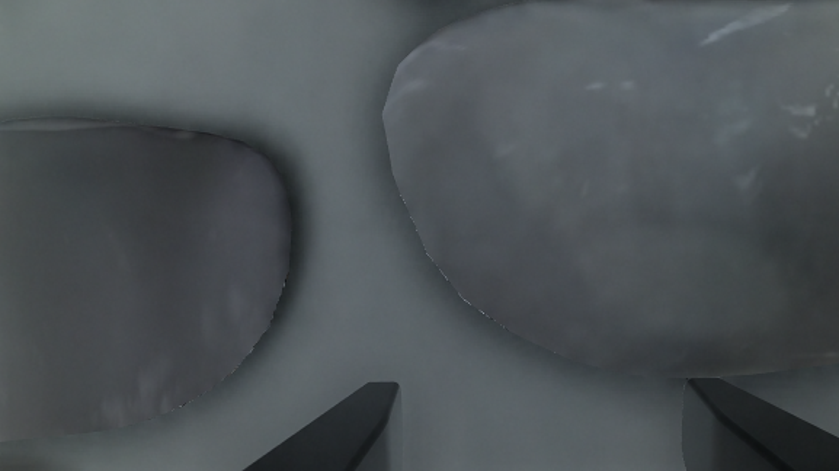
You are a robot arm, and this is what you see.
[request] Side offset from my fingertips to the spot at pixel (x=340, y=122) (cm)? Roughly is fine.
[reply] left by 3
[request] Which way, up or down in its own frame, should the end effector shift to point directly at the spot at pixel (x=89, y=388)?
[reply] down
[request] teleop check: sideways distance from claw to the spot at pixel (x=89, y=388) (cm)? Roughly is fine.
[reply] left by 7
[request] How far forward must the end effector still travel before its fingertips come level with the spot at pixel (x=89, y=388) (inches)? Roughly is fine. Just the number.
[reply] 1
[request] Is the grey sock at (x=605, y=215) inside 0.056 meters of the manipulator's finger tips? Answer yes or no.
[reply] yes
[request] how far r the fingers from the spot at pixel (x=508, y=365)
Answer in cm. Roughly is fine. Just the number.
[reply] 4
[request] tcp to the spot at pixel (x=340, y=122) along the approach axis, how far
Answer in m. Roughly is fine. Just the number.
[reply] 0.05
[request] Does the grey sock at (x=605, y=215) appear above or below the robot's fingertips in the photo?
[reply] above
